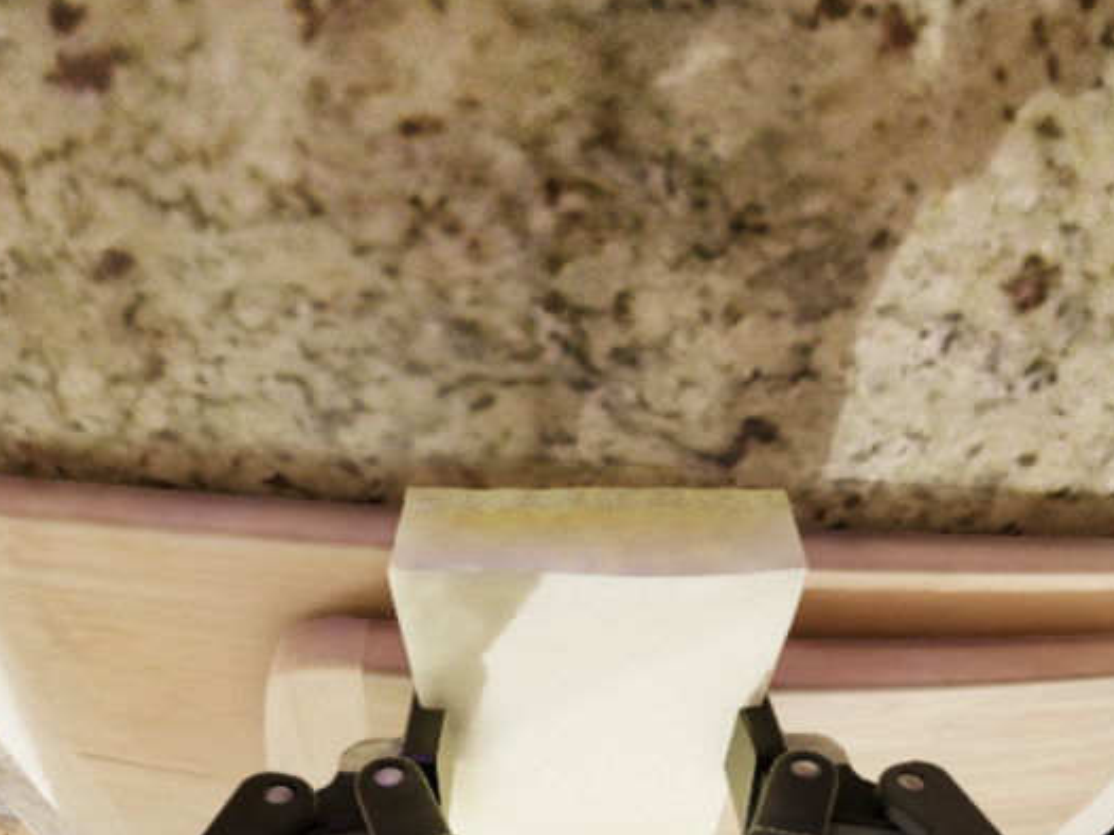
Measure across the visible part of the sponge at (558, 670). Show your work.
Real size ≈ 6.7 cm
Edge pixels: (411, 670), (772, 672)
Apparent size = sqrt((772 - 411)^2 + (672 - 670)^2) = 361 px
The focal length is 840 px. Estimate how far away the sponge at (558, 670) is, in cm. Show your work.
Distance from the camera = focal length * real size / apparent size = 840 * 6.7 / 361 = 15.6 cm
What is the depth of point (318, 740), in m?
0.229
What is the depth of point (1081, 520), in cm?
22.2
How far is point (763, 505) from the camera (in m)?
0.146
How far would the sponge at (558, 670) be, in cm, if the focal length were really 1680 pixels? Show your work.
Distance from the camera = focal length * real size / apparent size = 1680 * 6.7 / 361 = 31.2 cm
